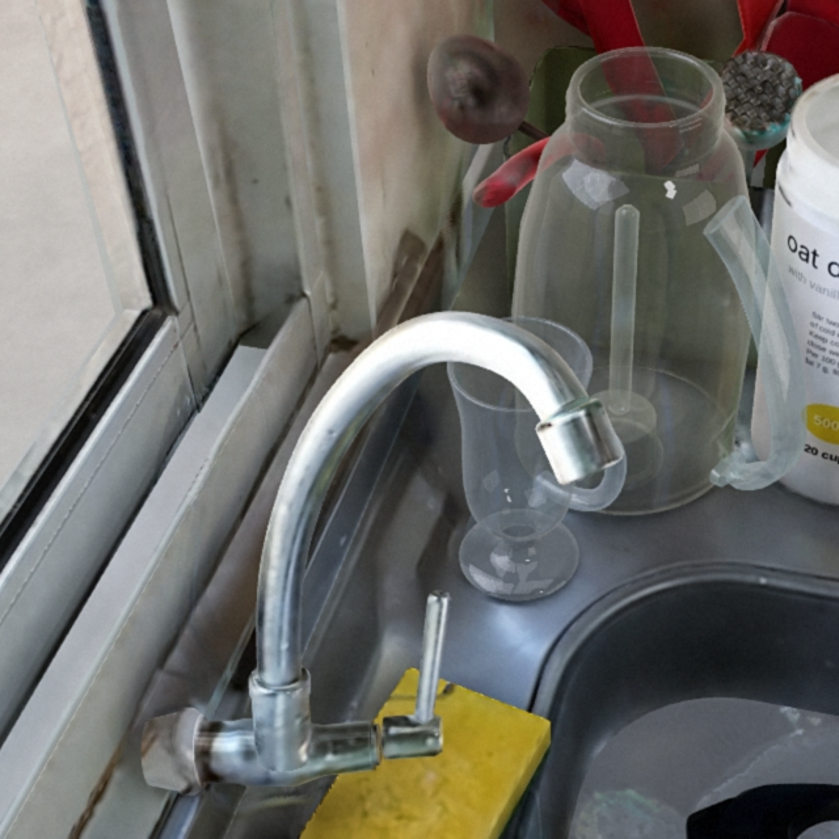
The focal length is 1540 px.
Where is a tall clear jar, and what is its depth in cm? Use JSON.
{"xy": [607, 253], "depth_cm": 67.9}
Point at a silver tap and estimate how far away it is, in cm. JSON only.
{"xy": [577, 438], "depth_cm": 46.5}
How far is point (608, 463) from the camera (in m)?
0.467
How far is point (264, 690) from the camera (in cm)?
57.4
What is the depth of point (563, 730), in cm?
71.2
